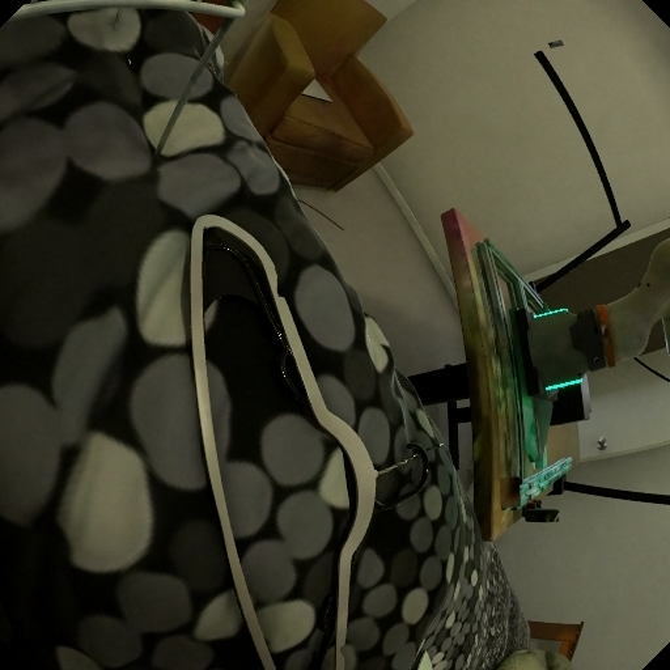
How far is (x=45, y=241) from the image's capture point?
134 millimetres

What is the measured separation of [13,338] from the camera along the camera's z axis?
0.388 feet

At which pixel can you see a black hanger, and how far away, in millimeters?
(217,280), 214 millimeters

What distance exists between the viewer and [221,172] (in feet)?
0.779

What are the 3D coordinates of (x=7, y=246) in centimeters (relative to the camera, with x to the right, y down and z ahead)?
(-20.7, -5.6, 11.4)

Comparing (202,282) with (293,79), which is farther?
(293,79)

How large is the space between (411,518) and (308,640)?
0.166m

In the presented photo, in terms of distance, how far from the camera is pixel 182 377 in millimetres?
181

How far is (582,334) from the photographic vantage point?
0.432 meters

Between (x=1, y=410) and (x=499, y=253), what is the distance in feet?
2.815

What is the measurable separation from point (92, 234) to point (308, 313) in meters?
0.189

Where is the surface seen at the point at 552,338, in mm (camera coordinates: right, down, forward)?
(400, 6, 479)

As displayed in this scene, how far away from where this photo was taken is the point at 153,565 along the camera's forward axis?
0.424ft

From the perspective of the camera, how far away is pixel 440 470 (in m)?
0.346

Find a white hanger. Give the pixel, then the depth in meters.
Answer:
(368, 488), 0.245 meters

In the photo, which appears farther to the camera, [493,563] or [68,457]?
[493,563]

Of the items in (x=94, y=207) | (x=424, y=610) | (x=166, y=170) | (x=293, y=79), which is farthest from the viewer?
(x=293, y=79)

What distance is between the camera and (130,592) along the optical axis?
11.4cm

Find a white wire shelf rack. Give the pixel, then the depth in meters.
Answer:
[229,13], 0.094 meters

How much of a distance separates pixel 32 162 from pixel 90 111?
74mm
